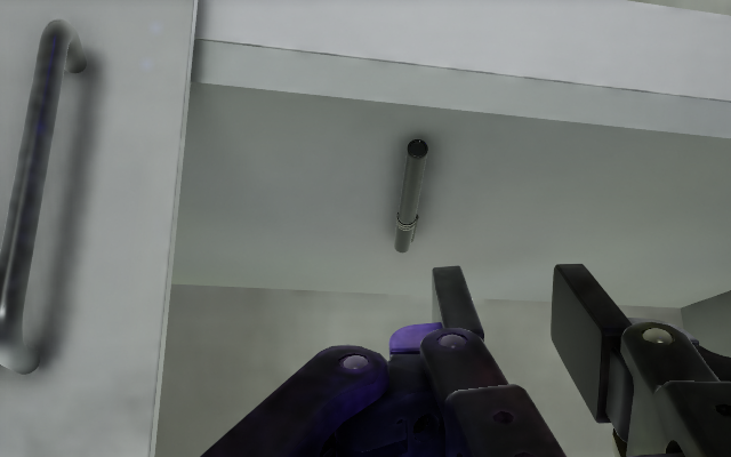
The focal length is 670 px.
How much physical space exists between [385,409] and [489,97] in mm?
193

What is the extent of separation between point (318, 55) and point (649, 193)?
201mm

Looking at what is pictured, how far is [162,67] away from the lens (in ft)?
0.78

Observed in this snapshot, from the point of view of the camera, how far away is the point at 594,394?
0.14 metres

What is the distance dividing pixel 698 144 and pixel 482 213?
121mm

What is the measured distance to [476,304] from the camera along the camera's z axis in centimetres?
57.9

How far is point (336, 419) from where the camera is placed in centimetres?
10.6

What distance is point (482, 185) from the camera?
1.146ft

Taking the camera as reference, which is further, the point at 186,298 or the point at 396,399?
the point at 186,298

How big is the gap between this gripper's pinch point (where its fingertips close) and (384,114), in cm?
13.1

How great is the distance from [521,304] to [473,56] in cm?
34.5

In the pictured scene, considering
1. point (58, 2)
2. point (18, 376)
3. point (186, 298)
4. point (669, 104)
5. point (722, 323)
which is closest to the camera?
point (18, 376)

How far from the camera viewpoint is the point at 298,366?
530mm

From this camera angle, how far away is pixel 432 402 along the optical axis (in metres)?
0.12

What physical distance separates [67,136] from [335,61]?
106 mm

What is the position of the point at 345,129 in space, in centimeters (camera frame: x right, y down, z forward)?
(-0.9, -4.3, 29.1)

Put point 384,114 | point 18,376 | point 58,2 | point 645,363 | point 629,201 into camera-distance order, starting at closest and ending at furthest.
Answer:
point 645,363
point 18,376
point 58,2
point 384,114
point 629,201

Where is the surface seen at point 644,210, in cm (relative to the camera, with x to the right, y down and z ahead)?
(16.1, -1.0, 38.5)

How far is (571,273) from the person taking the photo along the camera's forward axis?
6.21 inches

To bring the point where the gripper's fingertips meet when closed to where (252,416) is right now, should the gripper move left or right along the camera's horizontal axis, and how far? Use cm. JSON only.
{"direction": "left", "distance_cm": 5.3}

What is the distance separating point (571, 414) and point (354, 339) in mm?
195

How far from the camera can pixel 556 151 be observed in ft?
1.02

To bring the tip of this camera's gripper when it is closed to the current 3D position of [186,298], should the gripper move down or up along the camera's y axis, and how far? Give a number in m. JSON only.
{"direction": "down", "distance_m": 0.037}

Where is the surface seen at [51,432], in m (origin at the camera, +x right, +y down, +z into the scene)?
(-0.090, 0.058, 0.191)

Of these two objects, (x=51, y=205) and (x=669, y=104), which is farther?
(x=669, y=104)

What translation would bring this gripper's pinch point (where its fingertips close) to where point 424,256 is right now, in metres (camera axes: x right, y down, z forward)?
(0.006, 0.001, 0.296)

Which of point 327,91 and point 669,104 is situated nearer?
point 327,91
